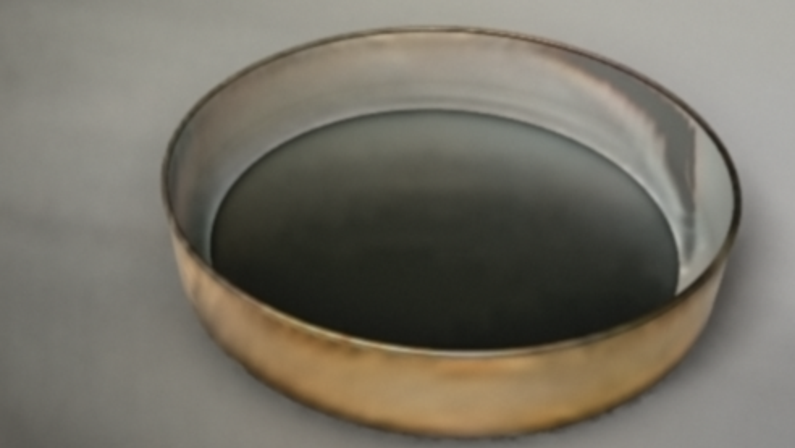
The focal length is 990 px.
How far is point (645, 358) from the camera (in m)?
0.108
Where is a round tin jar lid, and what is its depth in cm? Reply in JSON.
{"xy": [335, 202], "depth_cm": 14.5}
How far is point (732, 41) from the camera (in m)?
0.184
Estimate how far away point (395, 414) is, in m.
0.107
